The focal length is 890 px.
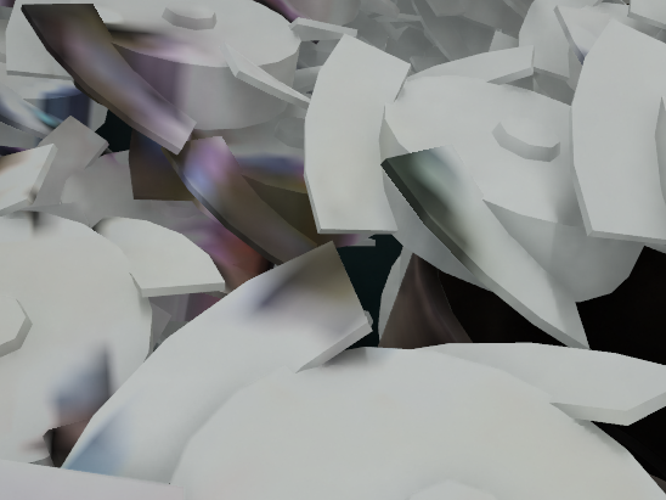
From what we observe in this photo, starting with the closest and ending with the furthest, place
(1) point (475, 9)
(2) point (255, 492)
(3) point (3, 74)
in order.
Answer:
(2) point (255, 492)
(3) point (3, 74)
(1) point (475, 9)

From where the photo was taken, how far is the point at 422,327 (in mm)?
86

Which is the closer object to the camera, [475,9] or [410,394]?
[410,394]

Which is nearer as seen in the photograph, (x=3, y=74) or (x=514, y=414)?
(x=514, y=414)

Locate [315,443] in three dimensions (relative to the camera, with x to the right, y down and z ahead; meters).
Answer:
(-0.001, 0.011, 0.054)

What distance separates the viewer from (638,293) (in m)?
0.122

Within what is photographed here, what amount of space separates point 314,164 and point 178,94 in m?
0.035

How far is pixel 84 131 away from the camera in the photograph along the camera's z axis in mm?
141

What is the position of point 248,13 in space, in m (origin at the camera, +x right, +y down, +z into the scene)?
(-0.013, -0.036, 0.136)

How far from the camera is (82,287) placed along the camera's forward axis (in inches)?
4.00

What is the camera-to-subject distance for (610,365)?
6.5 centimetres

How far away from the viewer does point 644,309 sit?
4.84 inches

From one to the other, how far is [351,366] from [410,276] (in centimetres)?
3.4

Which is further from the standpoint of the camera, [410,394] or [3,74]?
[3,74]

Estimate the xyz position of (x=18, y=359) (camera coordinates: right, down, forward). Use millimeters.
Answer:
(-32, 11, 95)

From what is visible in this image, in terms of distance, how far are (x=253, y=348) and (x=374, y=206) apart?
1.35 inches

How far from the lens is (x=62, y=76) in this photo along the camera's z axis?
0.409 feet

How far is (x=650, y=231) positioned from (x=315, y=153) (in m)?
0.035

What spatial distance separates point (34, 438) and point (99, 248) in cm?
2.4

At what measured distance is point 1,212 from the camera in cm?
10.5

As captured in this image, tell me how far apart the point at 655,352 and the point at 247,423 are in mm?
88

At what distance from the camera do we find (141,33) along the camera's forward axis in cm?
12.1

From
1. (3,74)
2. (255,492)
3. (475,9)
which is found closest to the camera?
(255,492)
